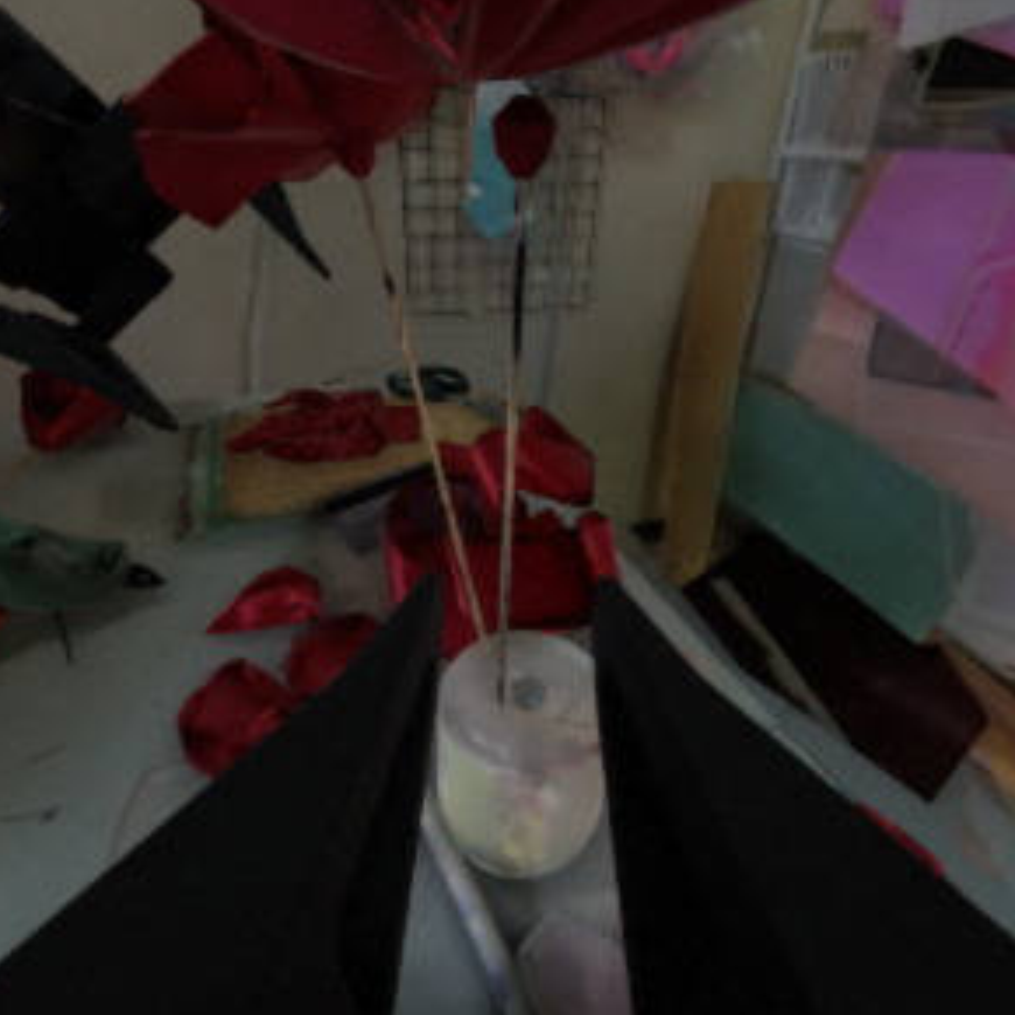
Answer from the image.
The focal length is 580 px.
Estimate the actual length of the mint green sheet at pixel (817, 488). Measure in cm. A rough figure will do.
47 centimeters.
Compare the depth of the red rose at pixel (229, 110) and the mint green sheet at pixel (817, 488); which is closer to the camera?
The red rose.
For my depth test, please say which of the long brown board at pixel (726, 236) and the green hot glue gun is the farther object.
The long brown board.
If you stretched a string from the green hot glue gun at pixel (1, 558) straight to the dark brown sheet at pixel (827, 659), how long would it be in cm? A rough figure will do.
127 centimeters.
